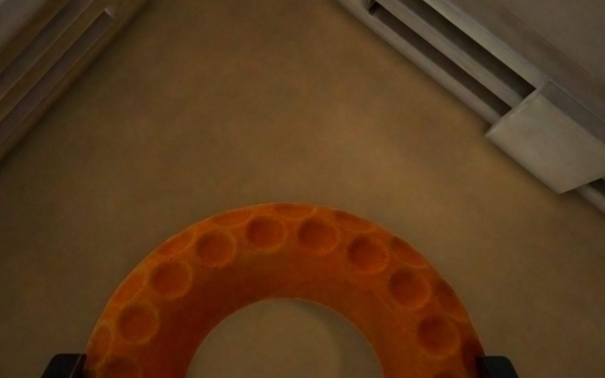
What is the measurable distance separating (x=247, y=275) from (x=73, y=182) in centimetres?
10.0

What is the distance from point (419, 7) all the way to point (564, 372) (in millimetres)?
124

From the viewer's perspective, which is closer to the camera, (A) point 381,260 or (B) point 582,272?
(A) point 381,260

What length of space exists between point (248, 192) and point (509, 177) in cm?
8.7

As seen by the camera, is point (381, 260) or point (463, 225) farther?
point (463, 225)

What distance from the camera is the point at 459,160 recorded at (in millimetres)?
241

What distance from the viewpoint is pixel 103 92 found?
0.240m

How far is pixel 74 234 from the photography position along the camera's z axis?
0.232 meters

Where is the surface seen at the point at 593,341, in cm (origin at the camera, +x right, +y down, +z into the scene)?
(9.4, 4.9, 23.3)

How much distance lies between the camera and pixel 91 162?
0.773 feet

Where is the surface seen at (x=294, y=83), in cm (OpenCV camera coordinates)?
(-0.3, -3.5, 24.3)

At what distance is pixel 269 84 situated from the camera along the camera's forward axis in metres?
0.242

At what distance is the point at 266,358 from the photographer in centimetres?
22.8

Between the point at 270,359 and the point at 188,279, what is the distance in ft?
0.267

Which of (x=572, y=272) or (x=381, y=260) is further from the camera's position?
(x=572, y=272)

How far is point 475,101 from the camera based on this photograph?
0.778ft

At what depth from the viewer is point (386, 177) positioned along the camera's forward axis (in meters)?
0.239
